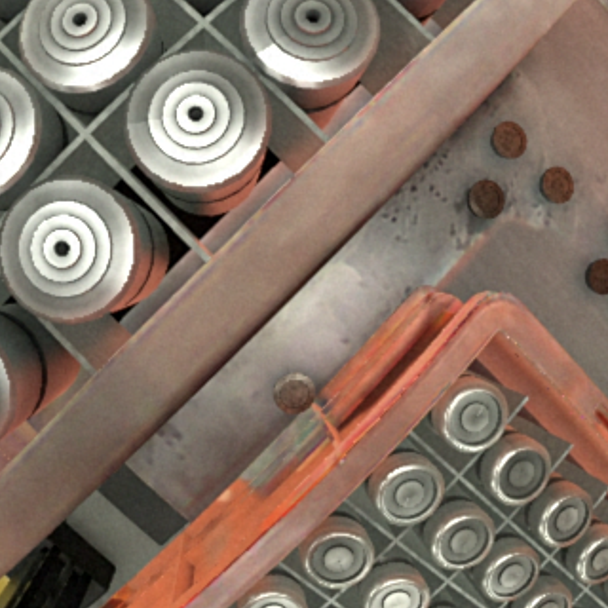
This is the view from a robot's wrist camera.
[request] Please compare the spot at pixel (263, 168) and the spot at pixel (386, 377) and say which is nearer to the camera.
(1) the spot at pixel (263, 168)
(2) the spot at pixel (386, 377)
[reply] (1)
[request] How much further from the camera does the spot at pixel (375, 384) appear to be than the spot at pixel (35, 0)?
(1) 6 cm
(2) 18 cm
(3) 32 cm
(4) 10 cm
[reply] (2)
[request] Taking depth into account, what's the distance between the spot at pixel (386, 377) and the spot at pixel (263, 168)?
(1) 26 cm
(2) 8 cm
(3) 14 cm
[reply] (3)
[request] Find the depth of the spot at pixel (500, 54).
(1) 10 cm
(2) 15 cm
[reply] (1)
